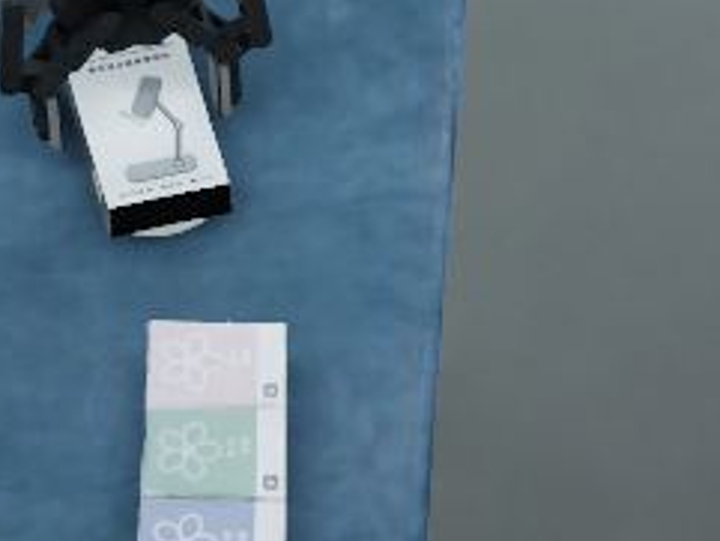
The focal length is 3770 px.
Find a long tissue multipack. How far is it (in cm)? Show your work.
Location: (219, 443)
Opposite edges: (141, 502), (283, 502)
Size in the image = 283 - 141 = 142 px
Actual size: about 7.0 cm
Distance = focal length * actual size / size in the image = 3770 * 7.0 / 142 = 185.8 cm
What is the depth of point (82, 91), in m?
2.047
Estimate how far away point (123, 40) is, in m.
1.985
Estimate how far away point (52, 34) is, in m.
1.995
